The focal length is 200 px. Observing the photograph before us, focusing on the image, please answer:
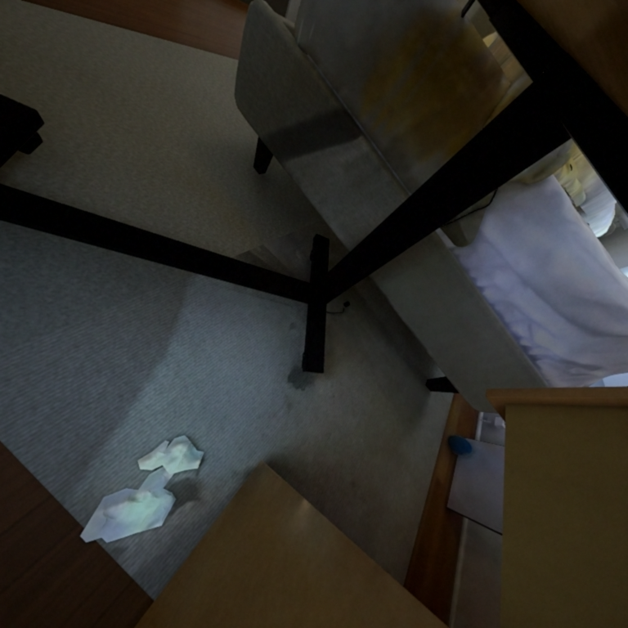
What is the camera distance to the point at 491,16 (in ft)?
1.16

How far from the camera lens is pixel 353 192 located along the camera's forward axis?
672 mm

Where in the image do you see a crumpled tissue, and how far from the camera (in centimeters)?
(150, 504), 45.5 centimeters

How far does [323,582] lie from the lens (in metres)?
0.24

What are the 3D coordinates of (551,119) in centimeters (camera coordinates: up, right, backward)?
(23.8, 29.1, -24.4)

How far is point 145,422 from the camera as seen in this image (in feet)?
1.66

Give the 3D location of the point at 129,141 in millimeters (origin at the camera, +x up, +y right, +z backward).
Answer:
(630, -675, -729)

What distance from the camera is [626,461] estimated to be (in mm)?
188

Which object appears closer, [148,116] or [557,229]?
[557,229]

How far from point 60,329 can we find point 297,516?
68.1 cm

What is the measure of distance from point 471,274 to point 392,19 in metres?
0.65

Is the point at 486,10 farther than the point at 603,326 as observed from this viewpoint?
No

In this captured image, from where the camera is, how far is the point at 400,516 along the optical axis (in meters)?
0.75

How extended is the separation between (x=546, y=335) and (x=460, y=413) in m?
0.74

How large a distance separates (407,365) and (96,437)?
1.17 m

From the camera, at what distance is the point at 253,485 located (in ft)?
1.63

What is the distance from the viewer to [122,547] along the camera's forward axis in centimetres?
42.3
